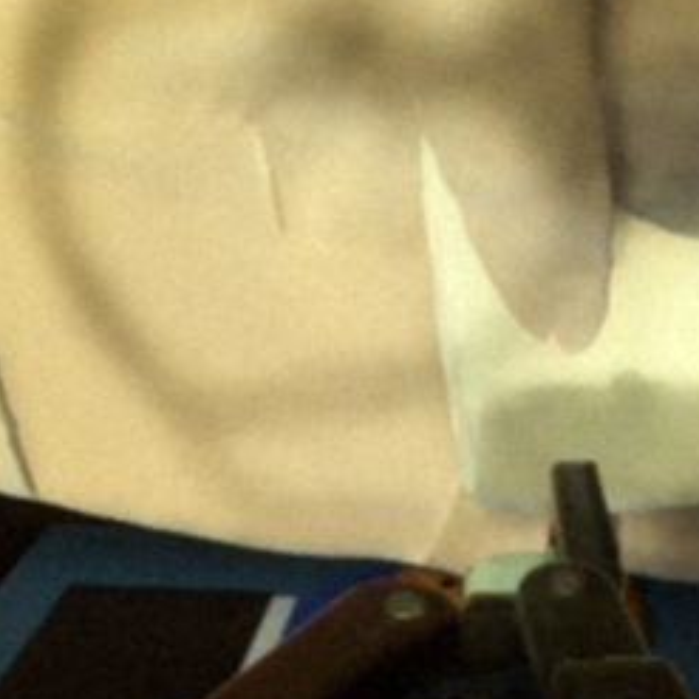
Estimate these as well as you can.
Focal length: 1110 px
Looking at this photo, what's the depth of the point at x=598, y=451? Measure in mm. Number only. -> 230
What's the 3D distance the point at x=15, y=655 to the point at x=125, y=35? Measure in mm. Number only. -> 140
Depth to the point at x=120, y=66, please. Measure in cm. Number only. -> 22.6
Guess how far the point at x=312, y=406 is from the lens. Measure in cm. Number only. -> 25.5
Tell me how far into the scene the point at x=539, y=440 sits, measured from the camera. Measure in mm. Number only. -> 233
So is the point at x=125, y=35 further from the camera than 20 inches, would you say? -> no
